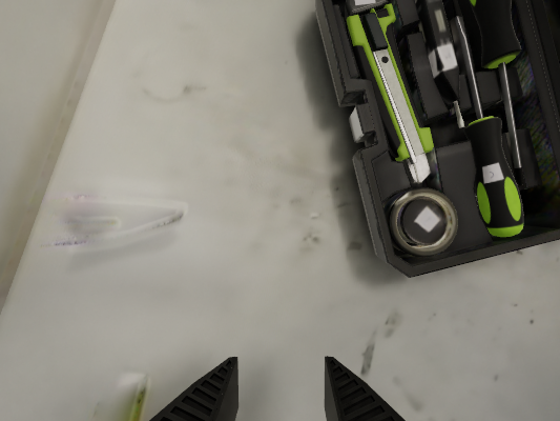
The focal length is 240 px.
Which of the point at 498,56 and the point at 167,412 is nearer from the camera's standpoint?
the point at 167,412

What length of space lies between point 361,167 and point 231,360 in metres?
0.149

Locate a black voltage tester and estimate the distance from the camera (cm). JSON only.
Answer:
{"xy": [428, 20], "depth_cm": 17.8}

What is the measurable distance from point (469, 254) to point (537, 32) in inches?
6.96

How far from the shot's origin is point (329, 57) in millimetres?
195

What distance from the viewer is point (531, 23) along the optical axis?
17.0 centimetres

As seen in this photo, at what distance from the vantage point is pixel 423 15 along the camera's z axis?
0.592 ft

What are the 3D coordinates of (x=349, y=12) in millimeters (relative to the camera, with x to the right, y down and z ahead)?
(57, -159, 189)

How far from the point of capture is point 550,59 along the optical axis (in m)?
0.170

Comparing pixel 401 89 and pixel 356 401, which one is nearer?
pixel 356 401

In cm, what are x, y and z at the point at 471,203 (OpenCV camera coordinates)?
(15.2, -0.6, 18.0)

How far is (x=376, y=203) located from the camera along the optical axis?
175mm

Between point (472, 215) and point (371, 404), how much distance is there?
163 millimetres

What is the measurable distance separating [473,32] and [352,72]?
5.00 inches

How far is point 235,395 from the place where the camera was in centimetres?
11.8

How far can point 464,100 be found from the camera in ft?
0.596

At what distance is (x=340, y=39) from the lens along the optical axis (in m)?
0.177
